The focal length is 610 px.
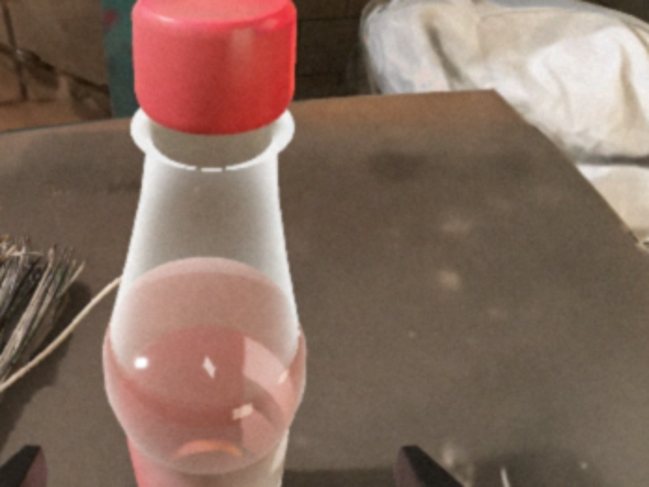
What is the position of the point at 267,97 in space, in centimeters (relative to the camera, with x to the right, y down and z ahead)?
(-0.8, -2.2, 9.1)

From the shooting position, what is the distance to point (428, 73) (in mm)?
616

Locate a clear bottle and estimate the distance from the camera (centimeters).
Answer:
[224,278], 11.2 centimeters

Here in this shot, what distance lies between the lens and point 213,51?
0.268 feet

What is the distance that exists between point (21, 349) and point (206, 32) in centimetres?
23.8

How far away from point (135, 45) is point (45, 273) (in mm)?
248

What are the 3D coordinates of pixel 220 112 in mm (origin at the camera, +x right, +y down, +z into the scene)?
(-15, -19, 88)

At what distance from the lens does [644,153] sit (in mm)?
650

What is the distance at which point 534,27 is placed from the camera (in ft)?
2.118

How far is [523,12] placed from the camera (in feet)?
2.364

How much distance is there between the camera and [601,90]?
0.607 m

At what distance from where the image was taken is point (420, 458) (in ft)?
0.449

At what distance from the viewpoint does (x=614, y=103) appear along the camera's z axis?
0.613 metres
